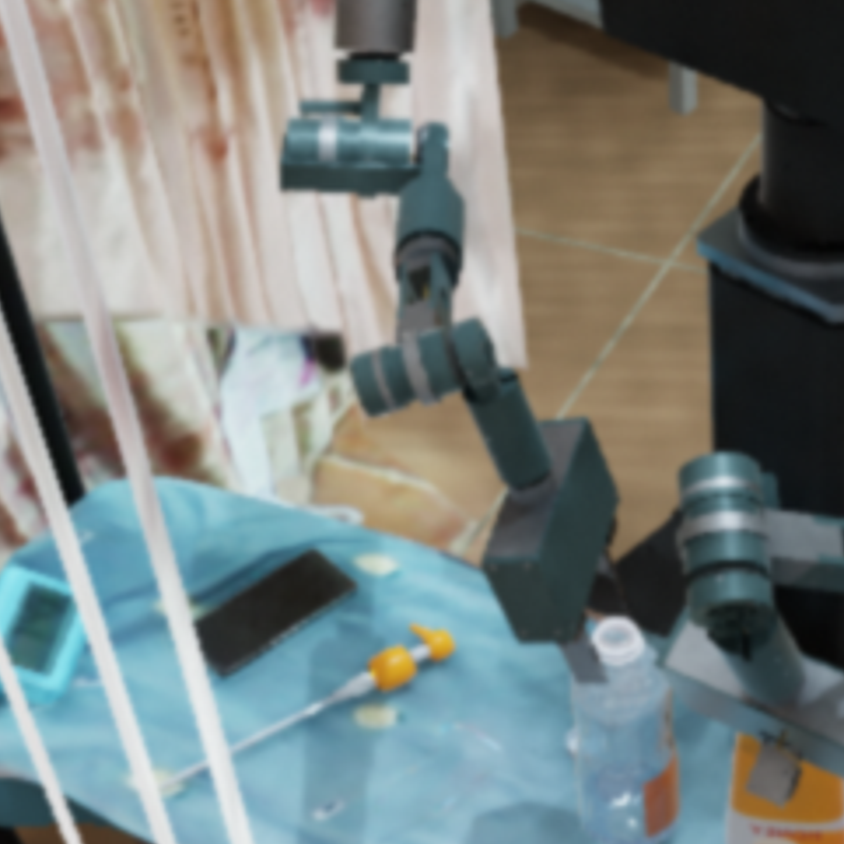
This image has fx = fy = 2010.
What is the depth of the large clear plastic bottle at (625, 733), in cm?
154.0
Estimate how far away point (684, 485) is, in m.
1.14
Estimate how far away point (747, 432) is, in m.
1.71
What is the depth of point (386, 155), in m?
1.63
